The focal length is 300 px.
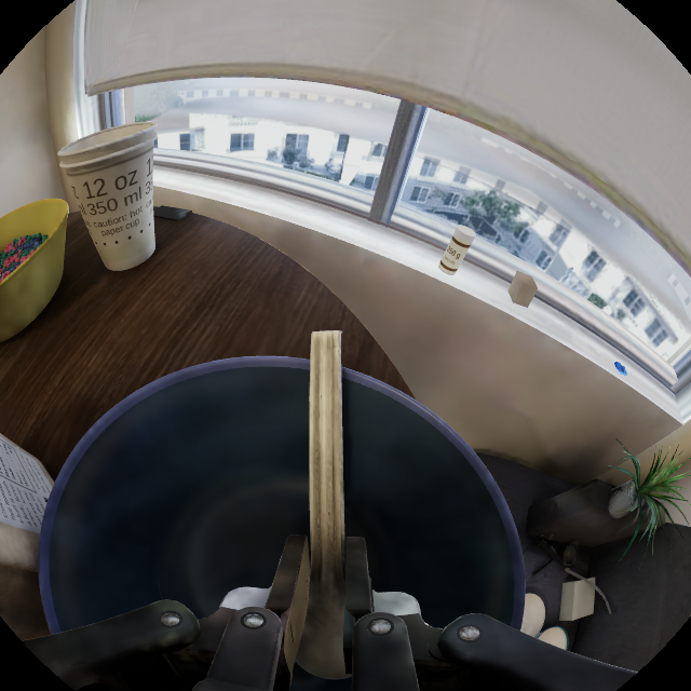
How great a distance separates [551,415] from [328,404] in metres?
0.97

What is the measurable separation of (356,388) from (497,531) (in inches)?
3.32

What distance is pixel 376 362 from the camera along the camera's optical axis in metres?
0.21

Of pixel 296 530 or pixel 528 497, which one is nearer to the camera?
pixel 296 530

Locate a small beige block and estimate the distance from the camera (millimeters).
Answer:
[523,297], 643 millimeters

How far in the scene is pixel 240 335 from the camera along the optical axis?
0.676ft

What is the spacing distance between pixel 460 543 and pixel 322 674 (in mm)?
80

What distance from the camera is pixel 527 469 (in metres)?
0.90

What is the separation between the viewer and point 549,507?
26.32 inches

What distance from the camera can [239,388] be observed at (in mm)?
120

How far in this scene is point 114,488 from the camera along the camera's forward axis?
0.288 ft

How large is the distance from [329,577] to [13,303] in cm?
27.4

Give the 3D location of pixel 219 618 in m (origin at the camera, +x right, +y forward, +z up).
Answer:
(-0.030, 0.047, -0.065)

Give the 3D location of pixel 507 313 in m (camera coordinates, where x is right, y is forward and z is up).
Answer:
(0.378, 0.632, 0.074)

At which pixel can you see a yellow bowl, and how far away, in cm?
(48, 263), 15.2 cm

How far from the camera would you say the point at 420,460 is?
122mm

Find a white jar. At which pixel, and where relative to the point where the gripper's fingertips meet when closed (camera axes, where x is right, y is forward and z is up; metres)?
[464, 243], offset (0.265, 0.509, 0.295)

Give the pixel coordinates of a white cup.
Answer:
(103,172)

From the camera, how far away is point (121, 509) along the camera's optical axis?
0.293 ft

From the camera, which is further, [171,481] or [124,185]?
[124,185]

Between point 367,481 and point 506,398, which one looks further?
point 506,398

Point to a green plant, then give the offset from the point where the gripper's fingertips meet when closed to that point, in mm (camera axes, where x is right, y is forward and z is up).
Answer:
(627, 491), offset (706, 363, -289)
